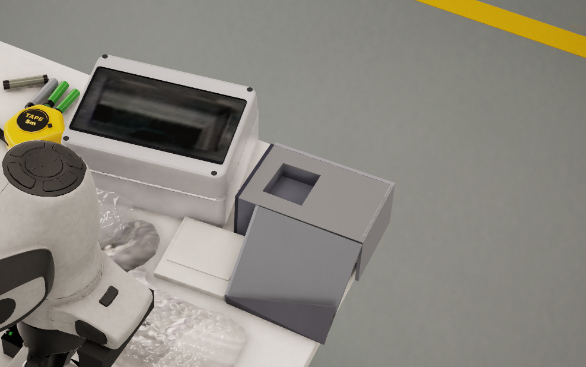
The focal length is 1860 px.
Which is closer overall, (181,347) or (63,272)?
(63,272)

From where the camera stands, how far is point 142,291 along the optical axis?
1.657 meters

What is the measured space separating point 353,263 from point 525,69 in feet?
4.366

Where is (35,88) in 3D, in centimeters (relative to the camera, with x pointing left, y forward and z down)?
(29.8, 214.4, -11.0)

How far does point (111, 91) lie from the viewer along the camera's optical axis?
6.681 ft

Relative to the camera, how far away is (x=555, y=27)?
325.5cm

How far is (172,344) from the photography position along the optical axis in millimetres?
1896

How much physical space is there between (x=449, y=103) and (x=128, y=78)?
116.8 centimetres

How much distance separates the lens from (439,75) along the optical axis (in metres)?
3.169

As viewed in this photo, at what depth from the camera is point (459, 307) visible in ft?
9.369

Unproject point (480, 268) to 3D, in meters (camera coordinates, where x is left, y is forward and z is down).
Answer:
(-0.293, 2.906, 0.132)

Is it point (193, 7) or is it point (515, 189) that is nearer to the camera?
point (515, 189)

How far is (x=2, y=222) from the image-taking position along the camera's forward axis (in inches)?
60.17

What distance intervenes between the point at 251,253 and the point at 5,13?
4.573 feet

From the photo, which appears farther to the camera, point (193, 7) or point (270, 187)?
point (193, 7)

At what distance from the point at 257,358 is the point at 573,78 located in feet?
4.632

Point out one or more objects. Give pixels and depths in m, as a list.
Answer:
- grey box (309, 237): 1.944 m

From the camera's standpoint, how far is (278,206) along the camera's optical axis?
1960mm
